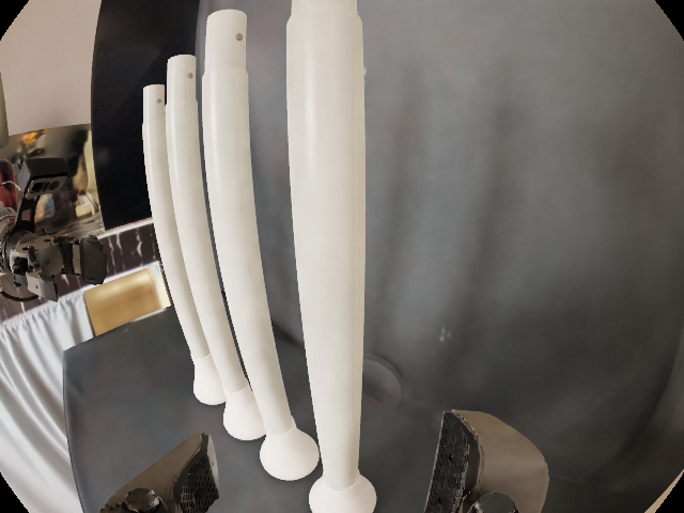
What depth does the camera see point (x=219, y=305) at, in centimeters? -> 23.0
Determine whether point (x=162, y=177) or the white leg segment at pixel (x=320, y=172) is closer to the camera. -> white leg segment at pixel (x=320, y=172)
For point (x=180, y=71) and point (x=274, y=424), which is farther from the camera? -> point (x=274, y=424)
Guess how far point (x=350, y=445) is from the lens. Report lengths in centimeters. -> 14.1
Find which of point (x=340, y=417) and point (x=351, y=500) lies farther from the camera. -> point (x=351, y=500)
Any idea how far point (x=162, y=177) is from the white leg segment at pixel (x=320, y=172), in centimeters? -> 23.2
